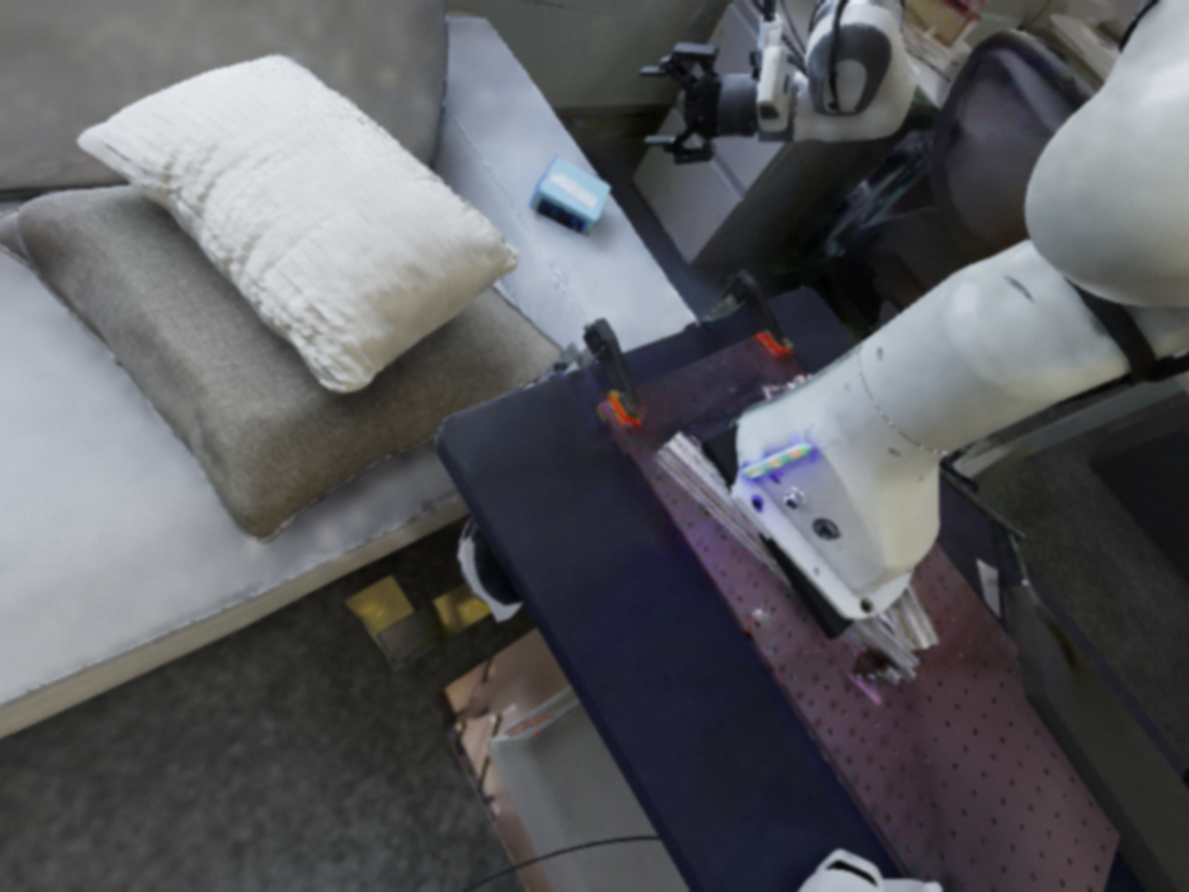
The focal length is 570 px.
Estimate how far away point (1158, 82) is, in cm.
23.4
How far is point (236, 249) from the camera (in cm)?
55.2
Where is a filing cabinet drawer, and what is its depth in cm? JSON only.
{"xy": [697, 203], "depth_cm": 179.5}
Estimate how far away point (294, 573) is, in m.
0.729
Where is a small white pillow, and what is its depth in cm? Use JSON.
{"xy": [205, 147], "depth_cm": 55.2}
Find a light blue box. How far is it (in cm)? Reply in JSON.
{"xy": [569, 184], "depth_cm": 102.3}
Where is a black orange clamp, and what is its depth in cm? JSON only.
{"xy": [764, 313], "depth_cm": 67.7}
